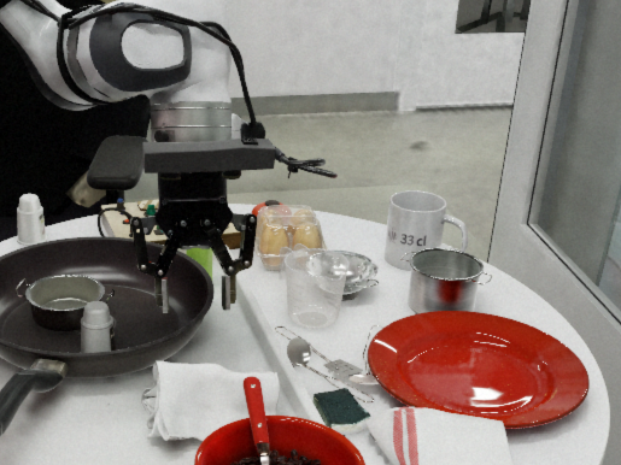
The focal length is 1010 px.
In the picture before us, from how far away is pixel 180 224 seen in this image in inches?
42.02

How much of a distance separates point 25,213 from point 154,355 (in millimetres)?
429

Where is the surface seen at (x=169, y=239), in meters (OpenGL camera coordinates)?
(-0.152, -0.007, -1.076)

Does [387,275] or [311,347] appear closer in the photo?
[311,347]

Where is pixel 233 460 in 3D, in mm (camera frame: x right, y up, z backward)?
(-77, -230, -1003)

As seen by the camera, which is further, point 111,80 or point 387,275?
point 387,275

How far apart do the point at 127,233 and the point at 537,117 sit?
4.575ft

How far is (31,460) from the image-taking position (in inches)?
39.99

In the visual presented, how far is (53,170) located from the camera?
2.215 metres

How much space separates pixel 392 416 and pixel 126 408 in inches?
11.68

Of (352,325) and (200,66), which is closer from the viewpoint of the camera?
(200,66)

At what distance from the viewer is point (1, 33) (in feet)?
7.162

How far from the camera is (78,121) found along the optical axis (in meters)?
2.212

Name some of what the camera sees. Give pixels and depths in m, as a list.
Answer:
- striped towel (445,449): 1.026 m
- white shaker (30,211): 1.472 m
- red bowl (223,447): 0.994 m
- red-handled utensil (259,436): 0.990 m
- red oval plate (469,378): 1.221 m
- steel pot (457,282): 1.328 m

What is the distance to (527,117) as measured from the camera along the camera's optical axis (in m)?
2.624

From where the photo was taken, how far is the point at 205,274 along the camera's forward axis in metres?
1.300

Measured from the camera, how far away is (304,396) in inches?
43.84

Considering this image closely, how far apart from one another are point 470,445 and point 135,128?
1372 millimetres
